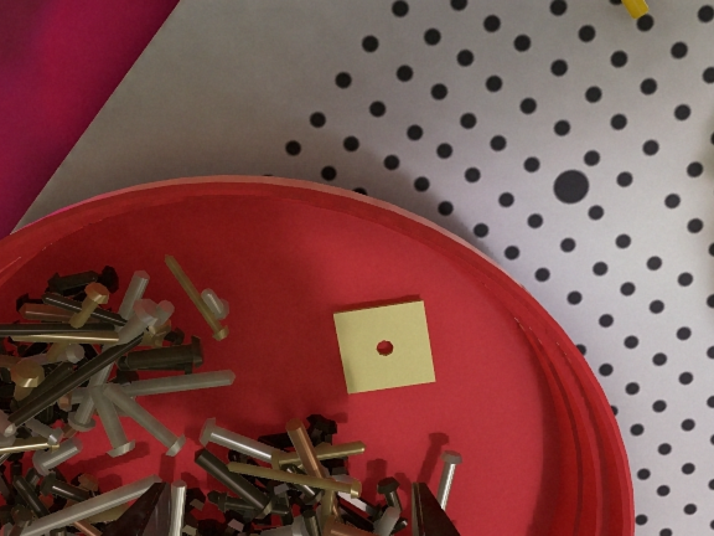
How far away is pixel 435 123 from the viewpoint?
0.19 metres

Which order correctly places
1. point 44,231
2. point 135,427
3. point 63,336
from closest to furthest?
point 44,231 < point 63,336 < point 135,427

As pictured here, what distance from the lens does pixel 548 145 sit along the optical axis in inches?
7.38

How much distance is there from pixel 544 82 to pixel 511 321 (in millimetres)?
43

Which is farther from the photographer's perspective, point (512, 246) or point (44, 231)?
point (512, 246)

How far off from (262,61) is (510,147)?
0.145ft

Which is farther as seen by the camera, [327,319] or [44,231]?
[327,319]

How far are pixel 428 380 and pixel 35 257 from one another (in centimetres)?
7.2

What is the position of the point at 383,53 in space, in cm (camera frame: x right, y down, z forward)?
(0.4, -3.5, 18.2)

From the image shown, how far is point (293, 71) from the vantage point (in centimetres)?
18.3

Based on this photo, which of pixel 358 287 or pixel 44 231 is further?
pixel 358 287

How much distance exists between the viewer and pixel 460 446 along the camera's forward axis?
20.6 cm

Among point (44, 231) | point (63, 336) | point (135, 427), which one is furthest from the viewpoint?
point (135, 427)

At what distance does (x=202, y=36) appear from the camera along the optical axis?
18.1 centimetres

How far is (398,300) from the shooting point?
0.20 meters

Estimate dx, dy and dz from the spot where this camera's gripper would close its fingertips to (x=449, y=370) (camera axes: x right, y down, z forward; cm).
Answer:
(2.7, -1.7, 2.5)

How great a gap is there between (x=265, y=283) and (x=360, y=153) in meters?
0.03

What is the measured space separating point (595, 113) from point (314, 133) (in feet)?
0.16

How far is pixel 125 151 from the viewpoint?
18.9 centimetres

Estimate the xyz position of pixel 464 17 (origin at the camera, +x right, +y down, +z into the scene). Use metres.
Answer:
(0.017, -0.041, 0.180)

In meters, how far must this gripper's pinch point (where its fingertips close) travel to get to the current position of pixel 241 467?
0.03

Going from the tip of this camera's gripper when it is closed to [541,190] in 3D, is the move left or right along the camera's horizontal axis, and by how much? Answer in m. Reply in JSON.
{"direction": "right", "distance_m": 0.042}

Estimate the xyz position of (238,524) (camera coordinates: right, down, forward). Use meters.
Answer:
(-0.022, 0.047, 0.203)

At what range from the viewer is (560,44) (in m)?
0.18

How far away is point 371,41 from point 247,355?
6.0 cm

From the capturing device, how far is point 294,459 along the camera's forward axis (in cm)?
19.7
